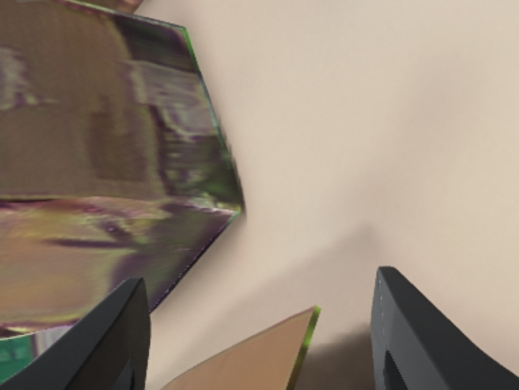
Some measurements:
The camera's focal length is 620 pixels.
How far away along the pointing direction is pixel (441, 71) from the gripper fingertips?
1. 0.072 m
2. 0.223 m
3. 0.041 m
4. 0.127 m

2

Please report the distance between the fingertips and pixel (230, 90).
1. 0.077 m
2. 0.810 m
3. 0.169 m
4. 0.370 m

4

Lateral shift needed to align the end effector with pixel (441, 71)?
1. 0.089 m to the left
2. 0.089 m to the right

2

